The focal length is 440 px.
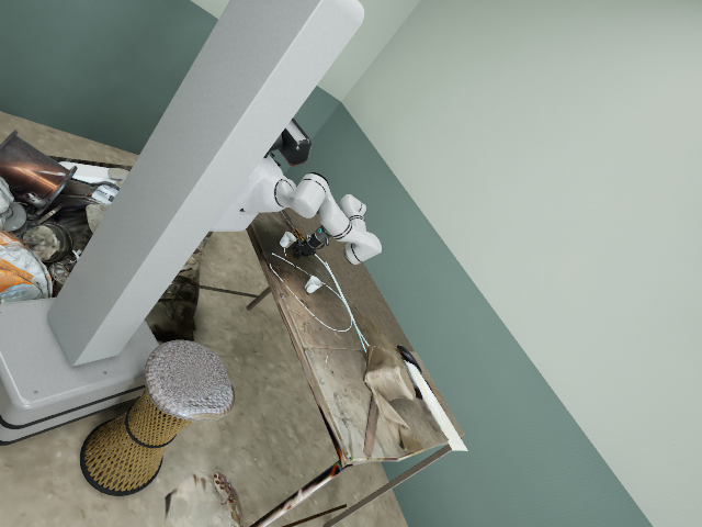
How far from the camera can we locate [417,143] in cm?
274.8

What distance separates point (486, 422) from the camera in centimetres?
214.9

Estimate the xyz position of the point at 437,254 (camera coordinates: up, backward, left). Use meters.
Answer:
(0.053, -2.507, -0.486)

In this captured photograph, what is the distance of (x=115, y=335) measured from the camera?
4.777ft

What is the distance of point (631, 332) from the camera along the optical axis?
5.994 ft

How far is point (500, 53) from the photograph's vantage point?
2.48 metres

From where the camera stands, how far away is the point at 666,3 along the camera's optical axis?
77.49 inches

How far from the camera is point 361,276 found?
6.795ft

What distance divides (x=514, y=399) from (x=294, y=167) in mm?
2344

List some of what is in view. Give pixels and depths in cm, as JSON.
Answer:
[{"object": "long white strip", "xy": [444, 425], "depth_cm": 162.6}, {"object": "brown cloth", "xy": [383, 385], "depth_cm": 145.5}, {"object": "grimy round motor", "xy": [55, 236], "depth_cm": 182.7}, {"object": "brown flat bar", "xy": [371, 417], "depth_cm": 137.8}, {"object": "round wicker stool", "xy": [177, 397], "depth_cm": 134.2}, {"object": "large copper wire spool", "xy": [30, 164], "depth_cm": 181.6}]

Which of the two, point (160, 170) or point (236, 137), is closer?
point (236, 137)

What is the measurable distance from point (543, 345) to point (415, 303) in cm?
73.5

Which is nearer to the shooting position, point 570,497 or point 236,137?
point 236,137

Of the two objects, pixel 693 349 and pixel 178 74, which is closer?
pixel 693 349

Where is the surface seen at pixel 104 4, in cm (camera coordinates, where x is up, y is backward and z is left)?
(131.6, -226.0, 125.4)

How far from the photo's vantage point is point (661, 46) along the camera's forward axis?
76.70 inches

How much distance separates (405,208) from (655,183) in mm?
1273

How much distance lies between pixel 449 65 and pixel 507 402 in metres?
1.96
